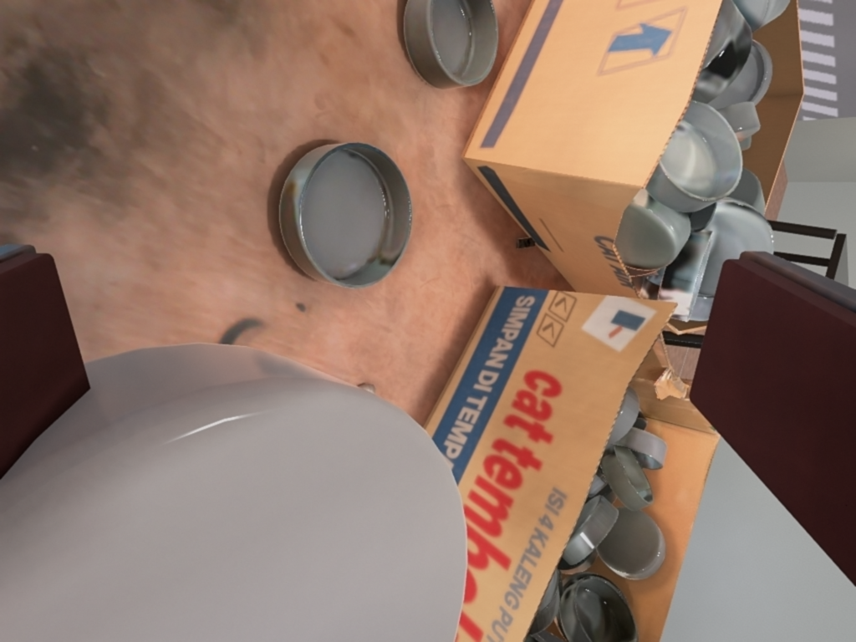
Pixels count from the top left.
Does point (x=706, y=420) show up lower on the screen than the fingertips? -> Yes.
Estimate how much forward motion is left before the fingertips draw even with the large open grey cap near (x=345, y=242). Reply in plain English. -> About 14.9 inches along the axis.
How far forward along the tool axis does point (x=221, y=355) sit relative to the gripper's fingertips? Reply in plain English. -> Around 0.6 inches to go.
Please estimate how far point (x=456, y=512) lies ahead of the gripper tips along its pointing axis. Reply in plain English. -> 0.8 inches along the approach axis.
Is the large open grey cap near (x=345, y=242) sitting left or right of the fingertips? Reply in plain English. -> left
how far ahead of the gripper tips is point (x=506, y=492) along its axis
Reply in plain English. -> Approximately 12.2 inches.
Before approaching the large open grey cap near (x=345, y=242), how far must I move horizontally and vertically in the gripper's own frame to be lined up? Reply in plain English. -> It's 2.2 inches left and 3.5 inches down.
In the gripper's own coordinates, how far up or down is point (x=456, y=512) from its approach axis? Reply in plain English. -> Jog 2.2 inches down.
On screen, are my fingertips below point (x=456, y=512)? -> No.
